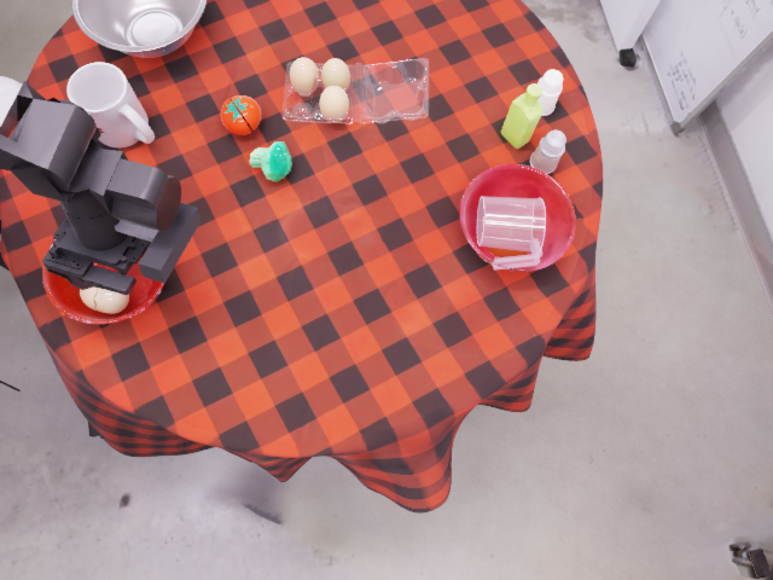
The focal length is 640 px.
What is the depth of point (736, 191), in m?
1.78
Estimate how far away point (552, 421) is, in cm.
159.1
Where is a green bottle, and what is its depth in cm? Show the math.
Location: (518, 121)
Edges: (509, 108), (538, 121)
Size in pixels = √((538 - 509)² + (121 - 108)²) = 32 px
Real size ≈ 4.6 cm
Distance from the camera = focal length · real size / size in pixels = 640 · 4.6 / 32 = 92.0 cm
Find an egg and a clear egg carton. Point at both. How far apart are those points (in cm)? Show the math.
Egg: at (300, 69), depth ≈ 94.2 cm
Clear egg carton: at (406, 83), depth ≈ 99.3 cm
Difference across the image ≈ 15.9 cm
Depth difference = 99.3 - 94.2 = 5.1 cm
Straight-line distance = √(difference across the image² + depth difference²) = √(15.9² + 5.1²) = 16.7 cm
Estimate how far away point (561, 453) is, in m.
1.57
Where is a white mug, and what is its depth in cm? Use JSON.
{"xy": [105, 82], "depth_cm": 93.0}
